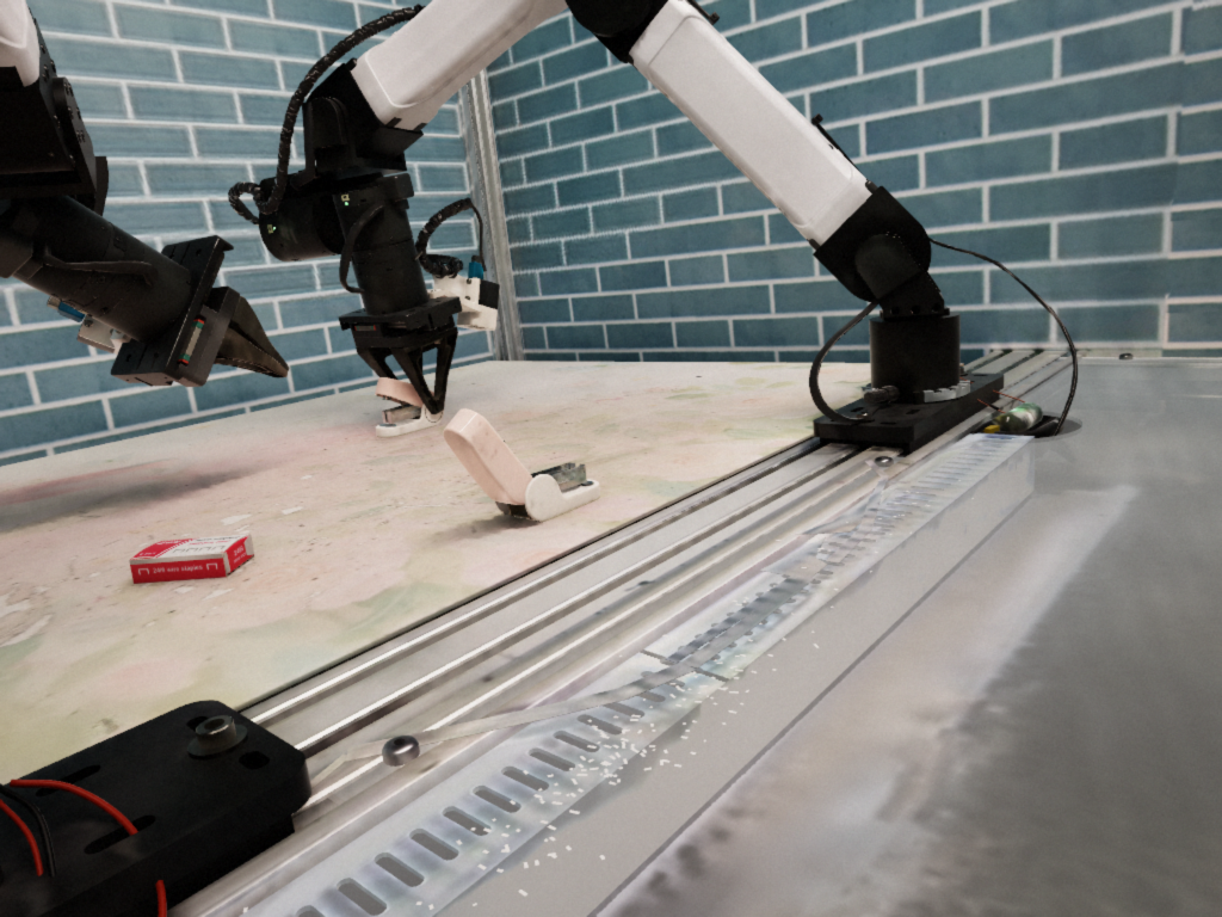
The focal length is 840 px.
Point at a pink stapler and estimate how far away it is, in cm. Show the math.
Position in the image: (405, 420)
Opposite edges: (408, 383), (410, 433)
Size in pixels = √((410 − 408)² + (433 − 383)²) = 50 px
True size ≈ 4.5 cm
Depth = focal length × true size ÷ size in pixels = 840 × 4.5 ÷ 50 = 75.6 cm
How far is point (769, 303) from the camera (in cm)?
103.0
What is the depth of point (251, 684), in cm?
31.3
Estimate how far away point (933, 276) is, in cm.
89.4
